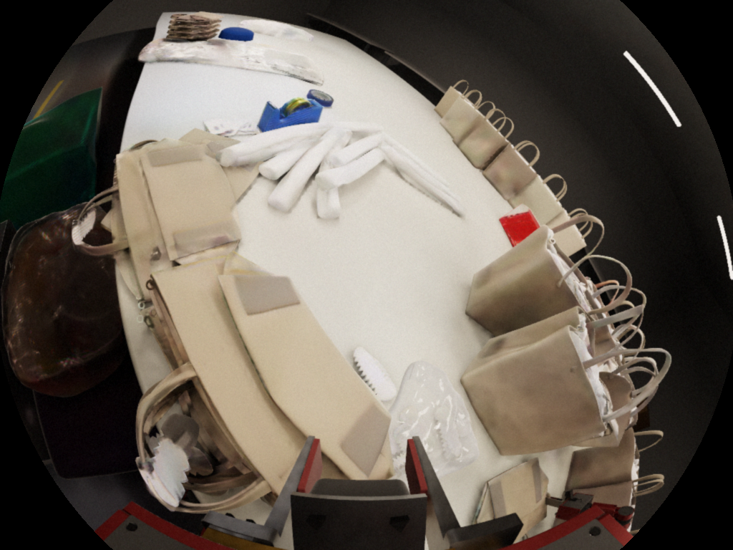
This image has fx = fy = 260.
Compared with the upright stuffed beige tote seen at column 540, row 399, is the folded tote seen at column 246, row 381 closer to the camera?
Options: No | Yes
Yes
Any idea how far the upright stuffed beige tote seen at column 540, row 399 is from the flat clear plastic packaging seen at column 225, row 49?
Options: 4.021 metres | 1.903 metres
1.903 metres
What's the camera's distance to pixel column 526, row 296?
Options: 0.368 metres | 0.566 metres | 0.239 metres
0.566 metres
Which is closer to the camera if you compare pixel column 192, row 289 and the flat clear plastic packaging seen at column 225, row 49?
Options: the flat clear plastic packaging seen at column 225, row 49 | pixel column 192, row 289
pixel column 192, row 289
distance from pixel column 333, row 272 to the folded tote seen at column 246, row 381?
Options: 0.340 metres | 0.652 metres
0.340 metres
